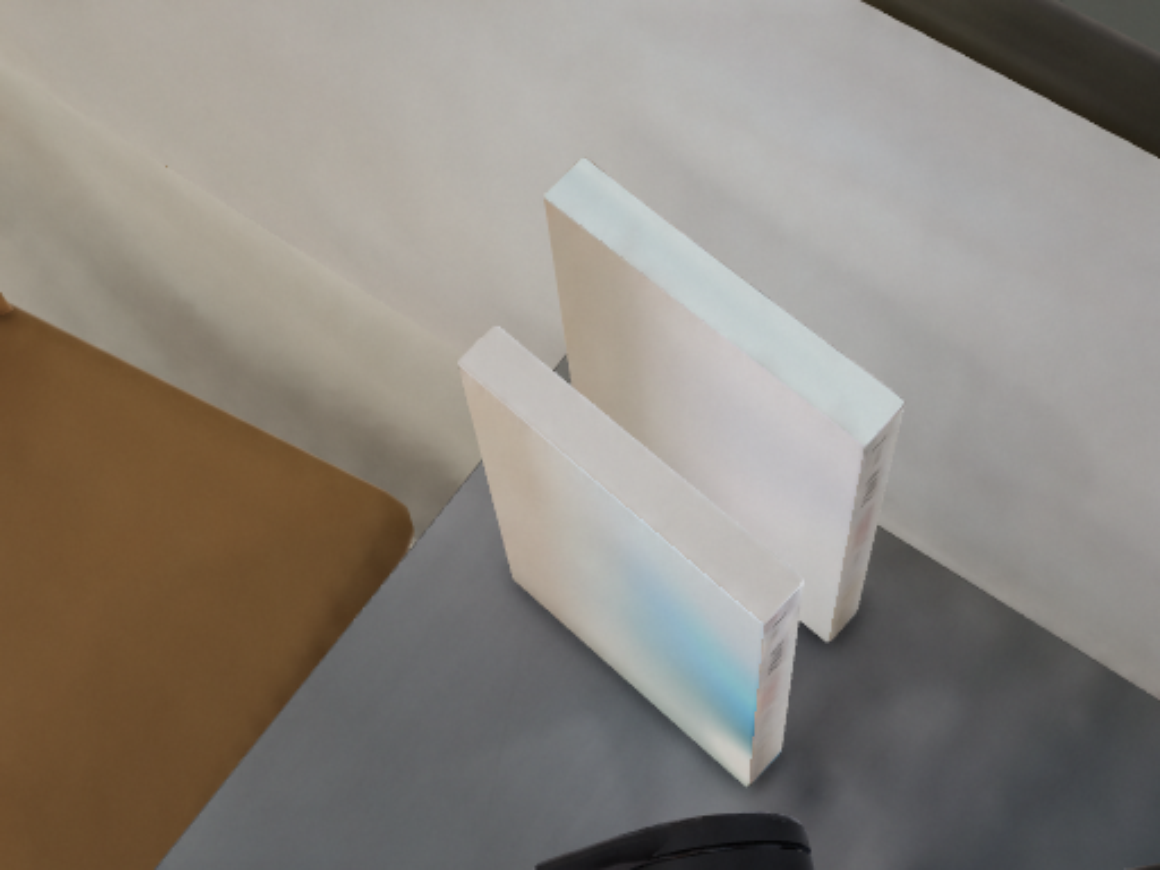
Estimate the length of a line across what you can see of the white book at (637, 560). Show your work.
Physical size ≈ 16.7 cm
Opposite edges: (469, 410), (788, 694)
Size in pixels = sqrt((788 - 469)^2 + (694 - 410)^2) = 427 px
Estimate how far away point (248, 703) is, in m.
1.198
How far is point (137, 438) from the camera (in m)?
1.274
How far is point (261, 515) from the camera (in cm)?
124.7
